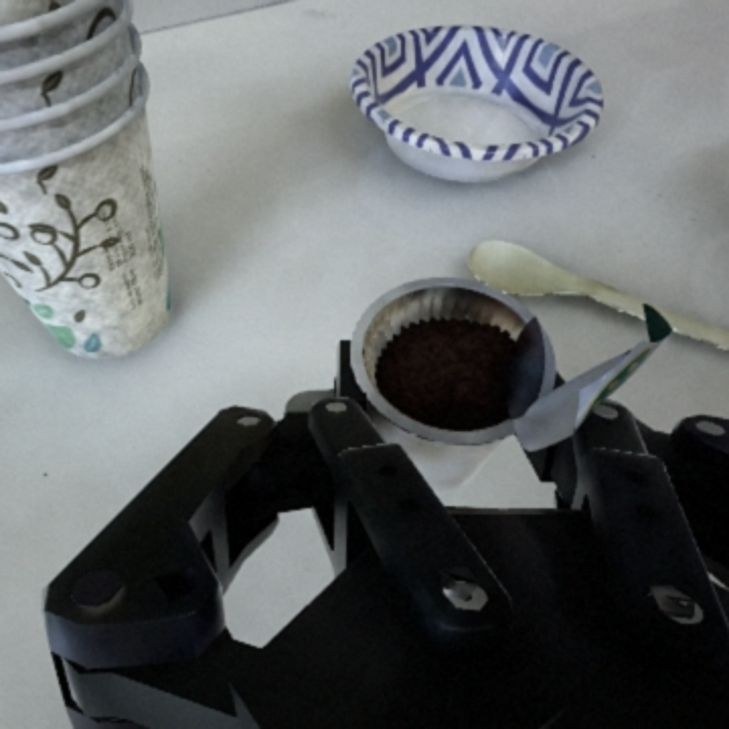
wrist-cam TCP alignment to the blue patterned paper bowl located at (x=460, y=110): 6.0 centimeters to the right and 6.5 centimeters up
TCP vertical move in camera frame for the stacked cup located at (x=43, y=134): up
remaining stroke from the fingertips to the spoon located at (x=527, y=280): 13.8 centimeters
the stacked cup located at (x=43, y=134) z-depth: 17.4 centimeters
